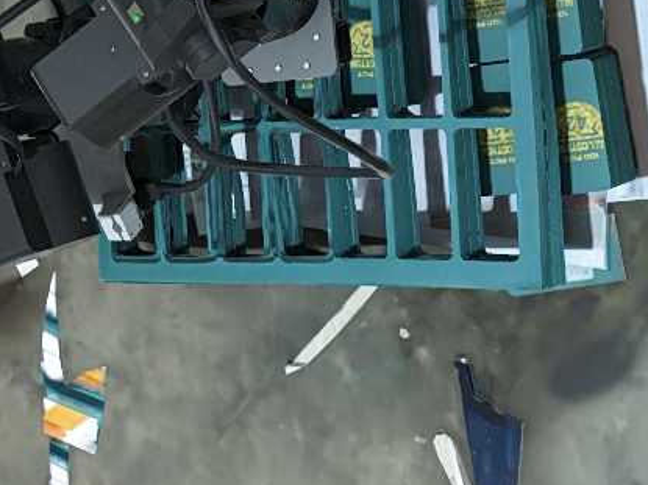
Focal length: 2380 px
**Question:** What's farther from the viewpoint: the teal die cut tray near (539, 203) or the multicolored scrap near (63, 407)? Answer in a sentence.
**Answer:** The multicolored scrap is deeper.

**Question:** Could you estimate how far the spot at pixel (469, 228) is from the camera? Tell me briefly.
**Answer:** Close to 4.7 feet.

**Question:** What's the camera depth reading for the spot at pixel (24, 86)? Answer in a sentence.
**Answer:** I'd say 4.4 feet.

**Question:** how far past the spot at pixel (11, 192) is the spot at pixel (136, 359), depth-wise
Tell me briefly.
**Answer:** Looks like 1.1 feet.

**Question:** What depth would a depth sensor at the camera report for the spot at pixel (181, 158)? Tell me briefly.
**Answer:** 5.1 feet or so.

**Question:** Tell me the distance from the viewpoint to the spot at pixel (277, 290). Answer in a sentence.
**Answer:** That's 5.2 feet.

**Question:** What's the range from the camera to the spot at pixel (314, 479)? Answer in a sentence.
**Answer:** It's roughly 5.2 feet from the lens.

